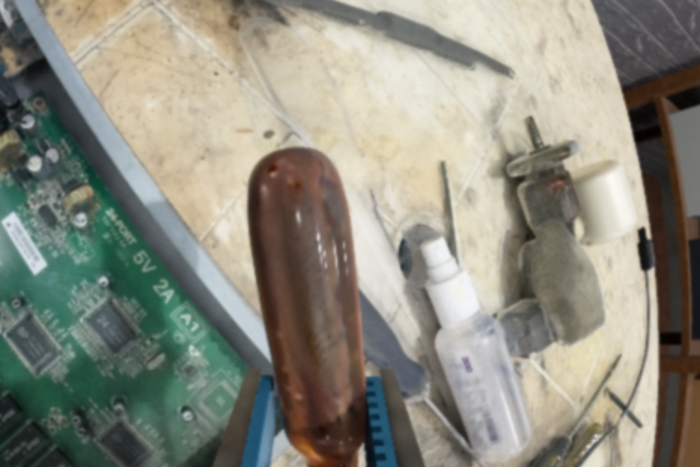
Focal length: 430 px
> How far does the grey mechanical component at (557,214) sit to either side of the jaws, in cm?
Maybe 17.1 cm right.
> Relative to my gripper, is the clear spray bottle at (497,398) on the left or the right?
Easy: right.
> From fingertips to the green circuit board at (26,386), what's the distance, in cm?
roughly 14.7 cm
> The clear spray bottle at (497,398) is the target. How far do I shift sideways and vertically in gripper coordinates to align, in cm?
The gripper should go 10.6 cm right and 9.3 cm down.
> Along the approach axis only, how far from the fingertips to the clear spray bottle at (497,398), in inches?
About 4.2 in.
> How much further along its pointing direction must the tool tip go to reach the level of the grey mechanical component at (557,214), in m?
About 0.184 m.
